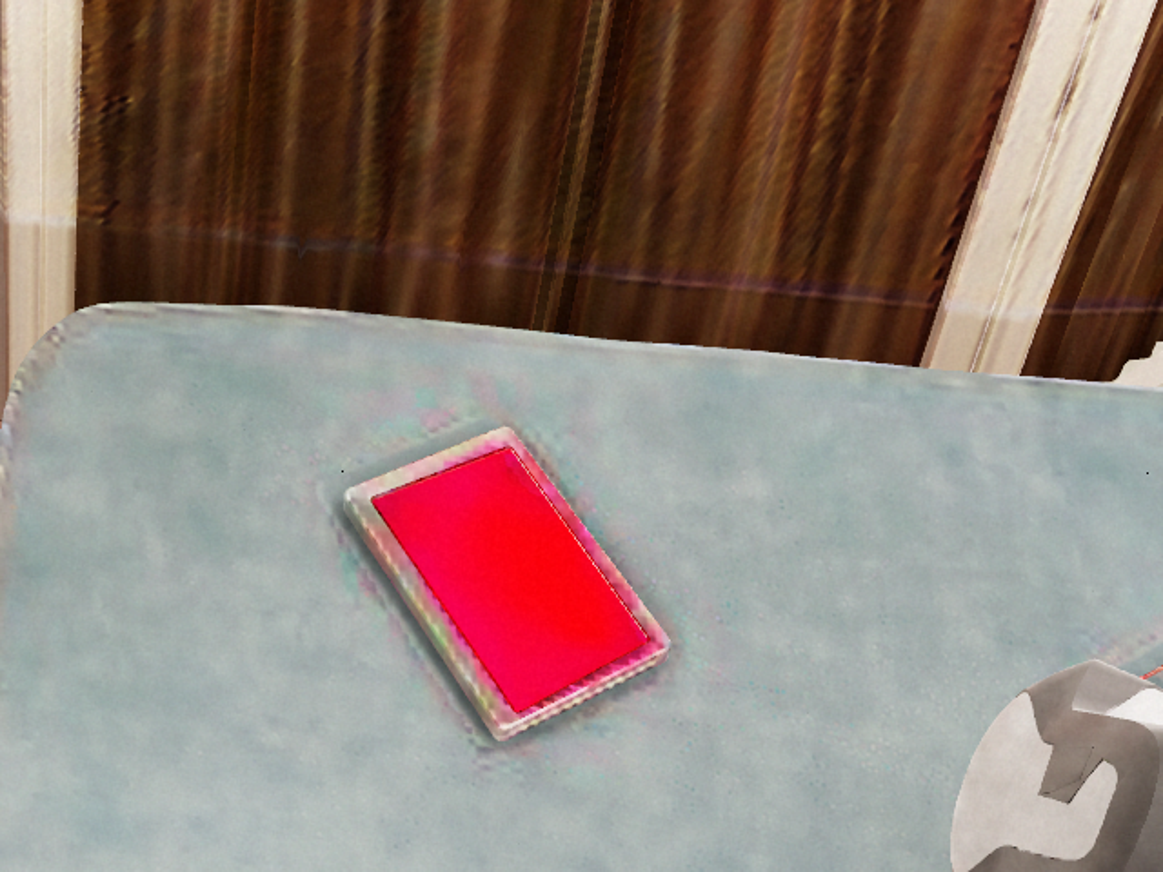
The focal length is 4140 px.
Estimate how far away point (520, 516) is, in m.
1.739
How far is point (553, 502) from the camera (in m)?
1.745
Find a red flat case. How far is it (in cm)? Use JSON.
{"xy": [533, 613], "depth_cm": 171.5}
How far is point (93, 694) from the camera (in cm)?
168.8
